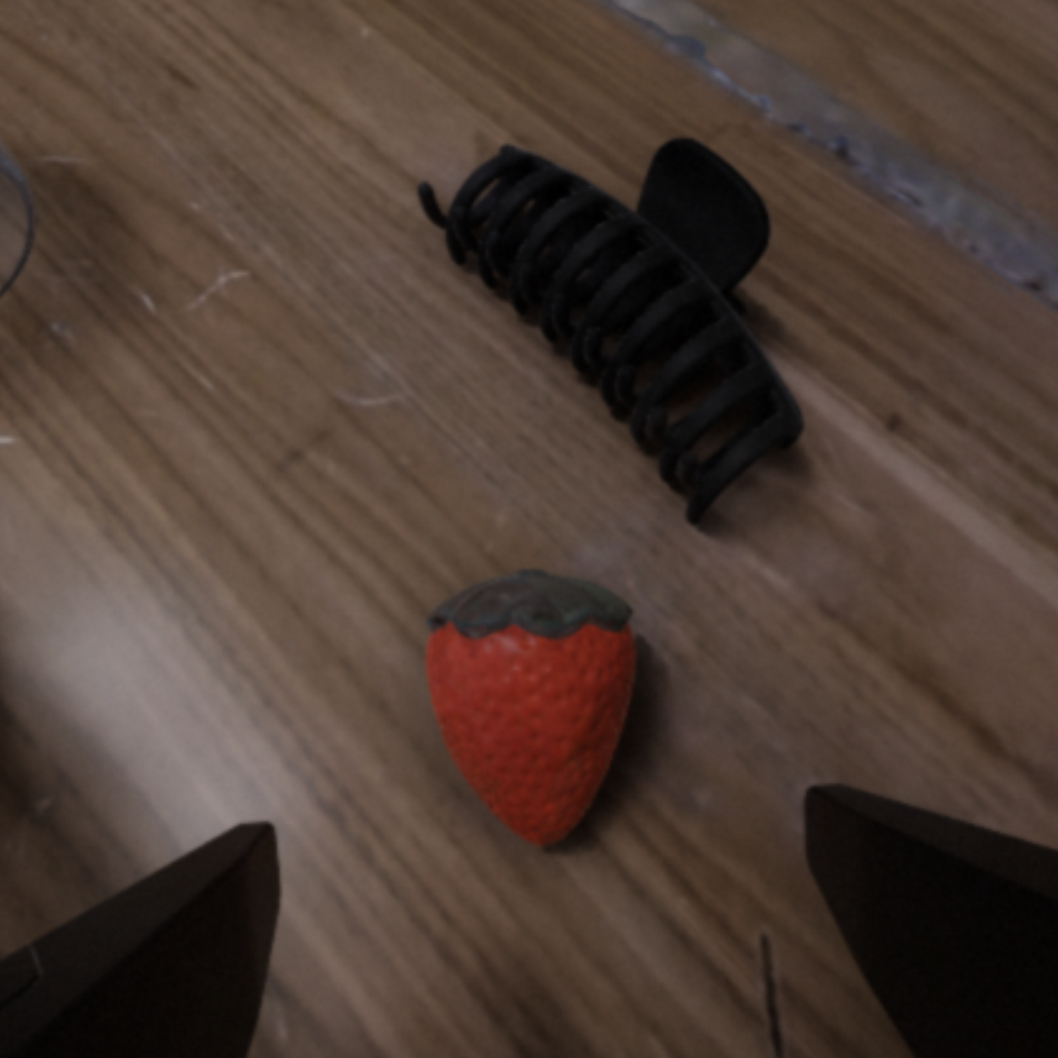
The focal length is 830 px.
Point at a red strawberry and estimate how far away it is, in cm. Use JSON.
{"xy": [532, 673], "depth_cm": 15.1}
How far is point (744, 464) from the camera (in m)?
0.182
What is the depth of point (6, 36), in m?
0.277
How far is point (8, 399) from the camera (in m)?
0.221
